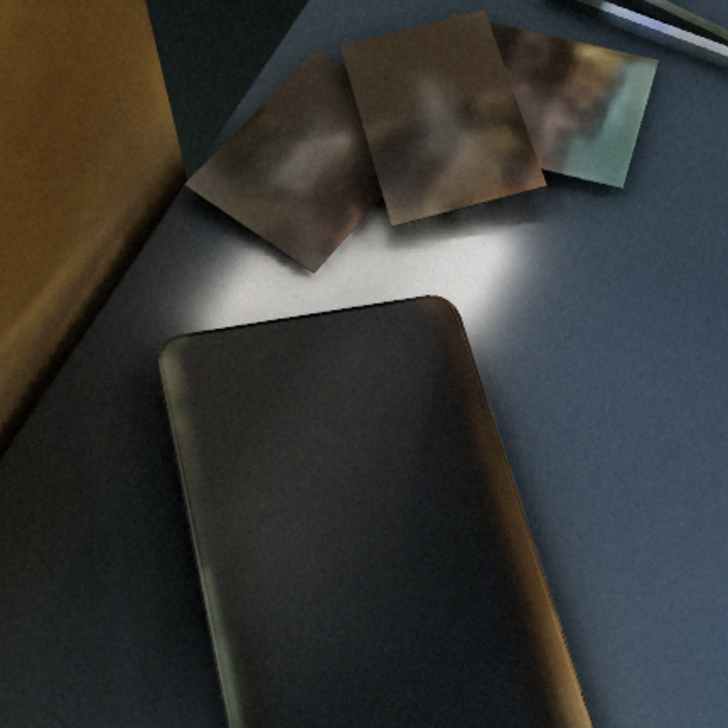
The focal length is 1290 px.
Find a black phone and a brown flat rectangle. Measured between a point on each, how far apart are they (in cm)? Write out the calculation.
Black phone: pixel (331, 477), depth ≈ 30.9 cm
Brown flat rectangle: pixel (432, 103), depth ≈ 35.8 cm
Gap in the image plane ≈ 10.3 cm
Depth gap = 35.8 - 30.9 = 4.9 cm
Distance = sqrt(gap in the image plane^2 + depth gap^2) = sqrt(10.3^2 + 4.9^2) = 11.4 cm
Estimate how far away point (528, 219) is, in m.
0.35
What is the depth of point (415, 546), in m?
0.30
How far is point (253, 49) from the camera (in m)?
1.38
